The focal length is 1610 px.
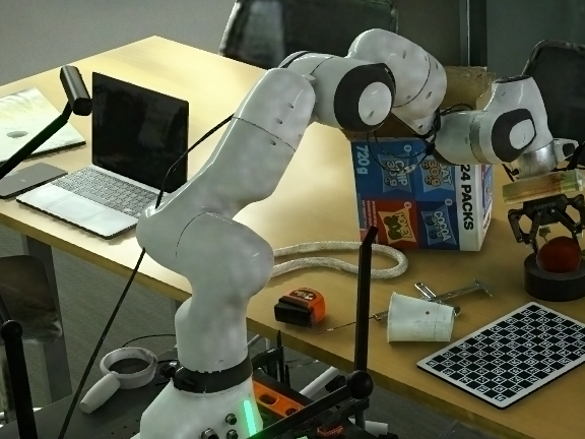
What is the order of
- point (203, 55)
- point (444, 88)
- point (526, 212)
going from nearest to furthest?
point (444, 88), point (526, 212), point (203, 55)

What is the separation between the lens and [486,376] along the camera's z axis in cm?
269.7

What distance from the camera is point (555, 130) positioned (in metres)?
3.550

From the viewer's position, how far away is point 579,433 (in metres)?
2.539

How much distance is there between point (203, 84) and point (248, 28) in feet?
0.877

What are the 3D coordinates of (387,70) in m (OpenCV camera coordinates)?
(0.150, -0.235, 2.540)

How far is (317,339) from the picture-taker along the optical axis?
112.42 inches

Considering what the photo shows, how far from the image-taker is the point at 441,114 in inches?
110.42

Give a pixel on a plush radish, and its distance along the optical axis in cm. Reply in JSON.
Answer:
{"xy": [566, 260], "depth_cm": 291.1}

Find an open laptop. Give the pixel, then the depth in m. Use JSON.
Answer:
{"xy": [145, 152], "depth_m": 3.447}

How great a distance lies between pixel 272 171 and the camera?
2.432 m

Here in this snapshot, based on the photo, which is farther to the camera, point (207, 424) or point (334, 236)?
point (334, 236)

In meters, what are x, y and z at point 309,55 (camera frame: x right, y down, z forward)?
(0.027, -0.260, 2.553)

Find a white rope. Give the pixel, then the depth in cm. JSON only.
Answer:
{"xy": [345, 268], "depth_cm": 306.7}

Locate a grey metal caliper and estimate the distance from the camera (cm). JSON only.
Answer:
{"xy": [481, 285], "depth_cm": 297.3}

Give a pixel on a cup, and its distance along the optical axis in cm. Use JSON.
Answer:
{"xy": [427, 319], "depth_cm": 278.6}

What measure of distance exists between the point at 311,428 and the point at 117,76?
1.699m

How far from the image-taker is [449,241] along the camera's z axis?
3.111 m

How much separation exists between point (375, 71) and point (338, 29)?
164.7 centimetres

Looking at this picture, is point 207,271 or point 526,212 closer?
point 207,271

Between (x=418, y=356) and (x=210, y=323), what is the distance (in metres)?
0.487

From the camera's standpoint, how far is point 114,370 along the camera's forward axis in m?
2.840
